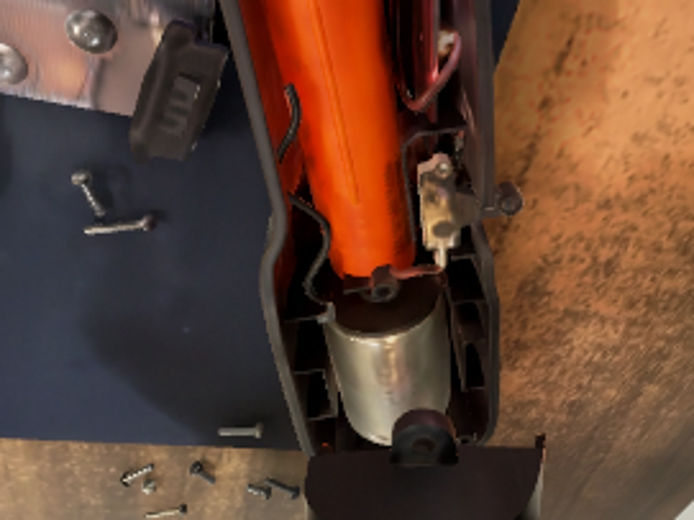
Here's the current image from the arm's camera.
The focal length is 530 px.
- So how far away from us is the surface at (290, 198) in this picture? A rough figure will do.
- 0.09 metres
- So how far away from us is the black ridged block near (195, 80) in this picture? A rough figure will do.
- 0.10 metres
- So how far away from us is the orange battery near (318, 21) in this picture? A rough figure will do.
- 0.07 metres
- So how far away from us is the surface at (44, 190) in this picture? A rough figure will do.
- 0.13 metres
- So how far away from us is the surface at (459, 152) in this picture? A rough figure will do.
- 0.10 metres
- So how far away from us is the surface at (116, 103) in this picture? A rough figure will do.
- 0.11 metres
